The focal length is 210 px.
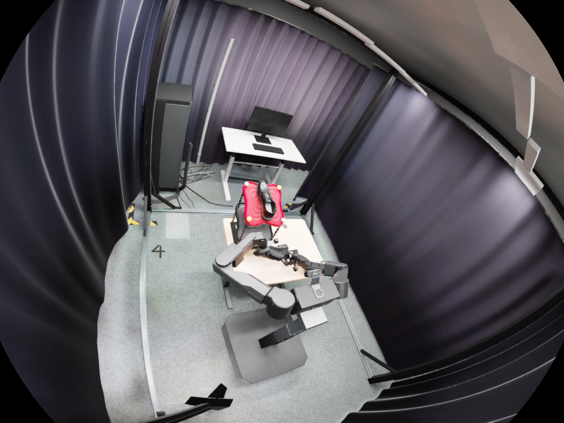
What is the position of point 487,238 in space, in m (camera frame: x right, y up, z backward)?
(1.725, -0.223, -1.188)

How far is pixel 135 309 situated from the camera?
1.434 m

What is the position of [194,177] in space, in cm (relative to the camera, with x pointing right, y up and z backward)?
(-124.9, 47.9, -283.9)

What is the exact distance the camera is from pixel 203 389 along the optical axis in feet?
4.026

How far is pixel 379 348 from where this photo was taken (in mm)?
2081

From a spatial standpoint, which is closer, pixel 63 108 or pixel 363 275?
pixel 63 108

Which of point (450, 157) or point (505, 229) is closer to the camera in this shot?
point (505, 229)

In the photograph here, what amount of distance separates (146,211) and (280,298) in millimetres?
1808

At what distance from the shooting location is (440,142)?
62.40 inches

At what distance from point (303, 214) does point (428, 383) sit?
2.727 metres

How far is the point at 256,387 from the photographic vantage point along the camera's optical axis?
140.1cm

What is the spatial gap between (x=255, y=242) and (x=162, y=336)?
1.229 meters

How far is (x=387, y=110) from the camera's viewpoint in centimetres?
208.6

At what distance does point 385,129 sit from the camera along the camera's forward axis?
219.5cm

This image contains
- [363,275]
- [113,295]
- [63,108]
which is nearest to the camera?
[63,108]

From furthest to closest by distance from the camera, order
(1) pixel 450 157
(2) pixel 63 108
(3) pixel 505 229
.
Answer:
(1) pixel 450 157
(3) pixel 505 229
(2) pixel 63 108

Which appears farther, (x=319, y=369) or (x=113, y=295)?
(x=319, y=369)

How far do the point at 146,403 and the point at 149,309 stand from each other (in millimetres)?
849

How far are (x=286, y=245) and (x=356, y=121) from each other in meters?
1.906

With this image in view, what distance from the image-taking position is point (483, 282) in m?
1.169

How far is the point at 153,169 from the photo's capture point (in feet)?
6.837

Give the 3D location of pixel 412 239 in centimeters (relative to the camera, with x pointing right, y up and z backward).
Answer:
(131.1, -28.1, -185.9)

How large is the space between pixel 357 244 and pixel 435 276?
3.563 ft
